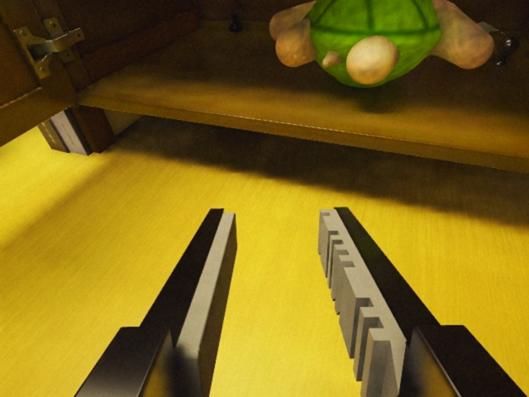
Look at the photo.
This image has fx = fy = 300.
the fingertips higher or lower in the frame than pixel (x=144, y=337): Higher
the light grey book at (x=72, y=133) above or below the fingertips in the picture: Above
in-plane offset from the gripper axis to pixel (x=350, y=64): Right: 0.074 metres, then up: 0.053 metres
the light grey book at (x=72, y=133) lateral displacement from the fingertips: Left: 0.277 metres
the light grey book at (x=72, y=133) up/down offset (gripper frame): Down: 0.028 metres
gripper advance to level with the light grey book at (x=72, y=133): 0.353 metres
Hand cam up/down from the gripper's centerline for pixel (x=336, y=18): Up
